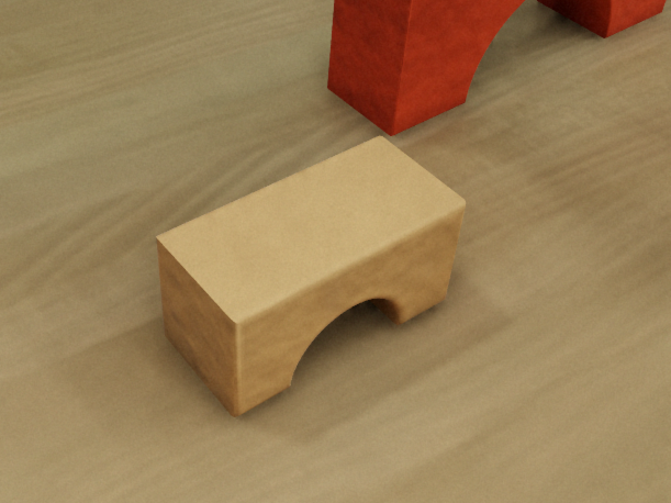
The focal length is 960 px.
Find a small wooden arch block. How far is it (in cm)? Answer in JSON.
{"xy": [295, 277], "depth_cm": 23.1}
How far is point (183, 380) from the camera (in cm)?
25.7
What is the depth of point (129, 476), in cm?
23.5
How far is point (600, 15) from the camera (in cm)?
37.8
